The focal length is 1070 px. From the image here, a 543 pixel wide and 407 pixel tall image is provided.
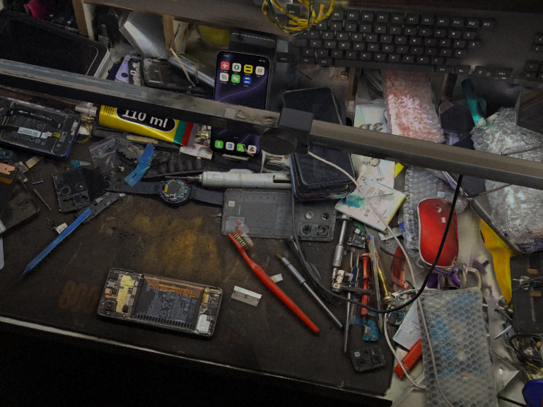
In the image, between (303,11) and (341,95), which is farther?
(341,95)

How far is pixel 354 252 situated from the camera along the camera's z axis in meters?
1.50

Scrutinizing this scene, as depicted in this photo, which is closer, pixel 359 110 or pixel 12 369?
pixel 359 110

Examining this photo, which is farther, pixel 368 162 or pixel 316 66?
pixel 316 66

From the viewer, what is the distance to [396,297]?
1.46 meters

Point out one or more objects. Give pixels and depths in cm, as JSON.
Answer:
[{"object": "black cable", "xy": [447, 225], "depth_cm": 125.3}]

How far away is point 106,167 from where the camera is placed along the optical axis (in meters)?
1.55

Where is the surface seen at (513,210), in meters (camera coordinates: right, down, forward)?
(0.324, 0.010, 1.428)

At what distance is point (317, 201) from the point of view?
153.0 centimetres

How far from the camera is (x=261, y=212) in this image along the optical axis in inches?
59.90

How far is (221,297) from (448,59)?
17.48 inches

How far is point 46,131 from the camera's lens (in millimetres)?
1553

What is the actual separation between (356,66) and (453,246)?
27.9 centimetres

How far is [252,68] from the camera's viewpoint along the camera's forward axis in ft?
4.80

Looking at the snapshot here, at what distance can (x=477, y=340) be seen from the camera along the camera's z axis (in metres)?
1.41

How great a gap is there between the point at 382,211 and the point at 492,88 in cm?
28.8

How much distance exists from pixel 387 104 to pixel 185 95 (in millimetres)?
396

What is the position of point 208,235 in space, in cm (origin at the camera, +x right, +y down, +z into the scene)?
(-8.8, 4.5, 150.6)
